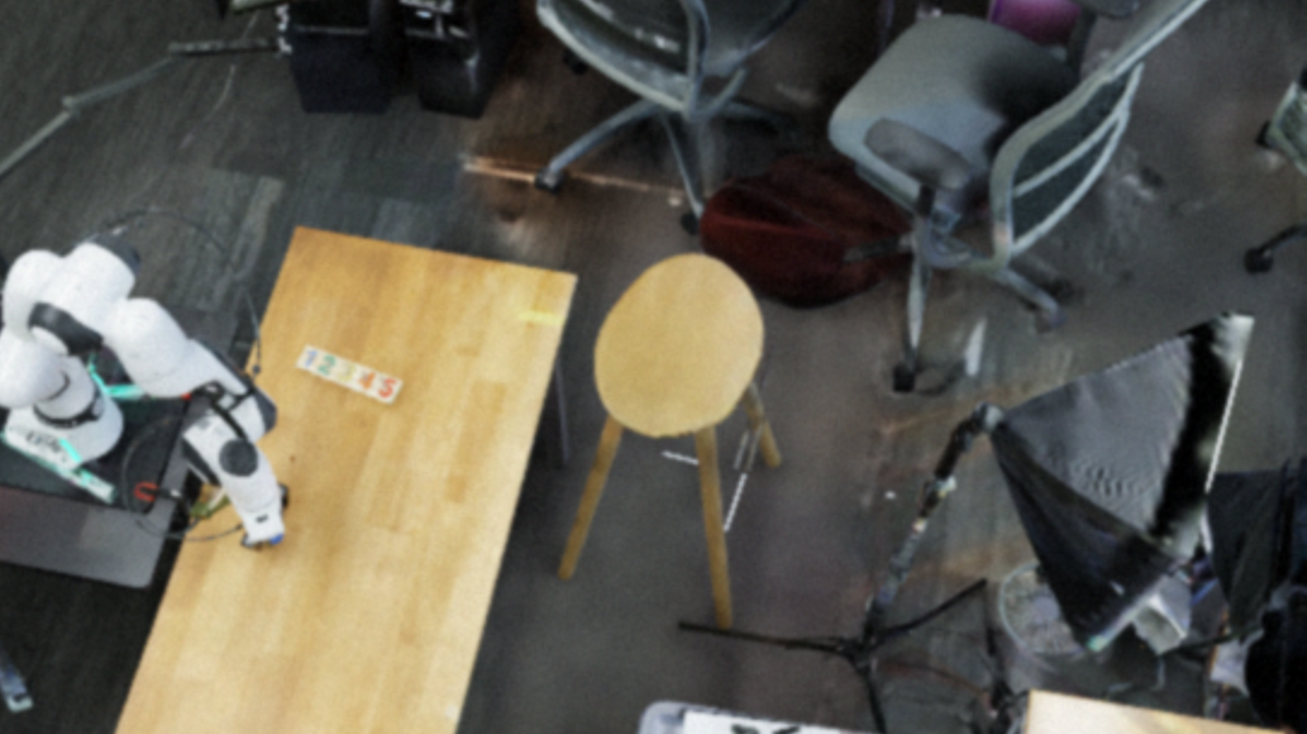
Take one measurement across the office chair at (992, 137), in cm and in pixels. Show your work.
Real size ≈ 56.0 cm
Edge pixels: (864, 75), (1089, 185)
Size in the image = √((1089 - 864)² + (185 - 75)²) = 250 px
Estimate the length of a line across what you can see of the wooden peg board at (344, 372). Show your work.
Real size ≈ 21.8 cm
Edge pixels: (300, 356), (399, 394)
Size in the image = √((399 - 300)² + (394 - 356)²) = 106 px
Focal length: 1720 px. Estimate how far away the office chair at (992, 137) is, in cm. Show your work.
Depth = focal length × real size / size in the image = 1720 × 56.0 / 250 = 385.3 cm
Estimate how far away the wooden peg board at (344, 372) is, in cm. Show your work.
Depth = focal length × real size / size in the image = 1720 × 21.8 / 106 = 353.7 cm
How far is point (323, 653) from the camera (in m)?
3.127
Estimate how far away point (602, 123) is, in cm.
442.1
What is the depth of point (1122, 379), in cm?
245.8
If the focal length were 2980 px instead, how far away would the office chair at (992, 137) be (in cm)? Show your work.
Depth = focal length × real size / size in the image = 2980 × 56.0 / 250 = 667.5 cm
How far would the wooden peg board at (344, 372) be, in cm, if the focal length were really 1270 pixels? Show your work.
Depth = focal length × real size / size in the image = 1270 × 21.8 / 106 = 261.2 cm
